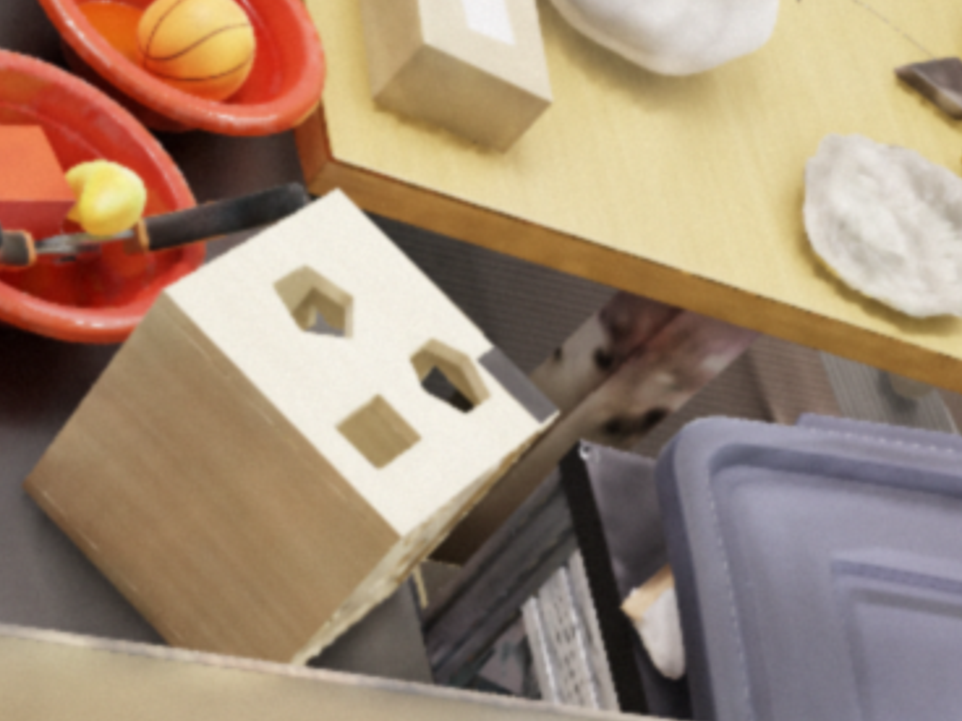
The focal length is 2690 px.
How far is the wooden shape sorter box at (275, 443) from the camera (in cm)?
118.8
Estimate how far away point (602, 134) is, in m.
1.566
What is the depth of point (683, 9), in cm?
157.7
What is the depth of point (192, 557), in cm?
115.4
